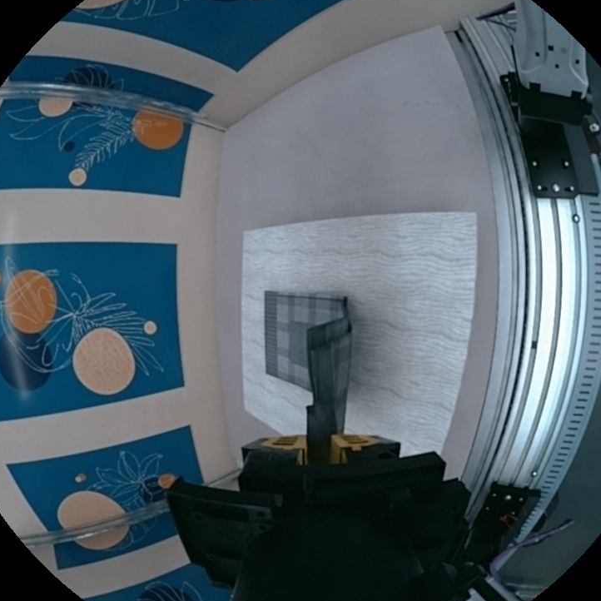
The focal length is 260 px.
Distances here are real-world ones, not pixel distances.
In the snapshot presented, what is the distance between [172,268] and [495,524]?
0.899m

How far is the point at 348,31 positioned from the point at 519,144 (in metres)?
0.390

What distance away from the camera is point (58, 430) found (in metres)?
0.385

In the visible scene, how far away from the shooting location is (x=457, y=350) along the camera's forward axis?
226 millimetres

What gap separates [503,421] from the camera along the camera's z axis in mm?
269

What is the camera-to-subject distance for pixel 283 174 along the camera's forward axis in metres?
0.521

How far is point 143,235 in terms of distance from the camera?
1.874 feet

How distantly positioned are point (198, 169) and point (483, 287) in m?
0.766

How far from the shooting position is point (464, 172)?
279 millimetres

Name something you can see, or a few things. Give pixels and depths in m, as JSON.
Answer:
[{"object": "short trousers", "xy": [291, 345], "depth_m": 0.377}]

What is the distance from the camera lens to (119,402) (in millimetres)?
528

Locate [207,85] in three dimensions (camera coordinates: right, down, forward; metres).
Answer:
(-0.248, -0.562, 0.480)

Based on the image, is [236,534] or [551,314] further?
[551,314]

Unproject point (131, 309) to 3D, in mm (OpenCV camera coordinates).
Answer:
(-432, 22, 560)

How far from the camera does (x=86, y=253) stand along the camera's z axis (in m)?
0.462

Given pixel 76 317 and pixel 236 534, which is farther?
pixel 76 317

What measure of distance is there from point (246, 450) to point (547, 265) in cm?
36.9

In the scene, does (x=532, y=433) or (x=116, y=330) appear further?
(x=116, y=330)
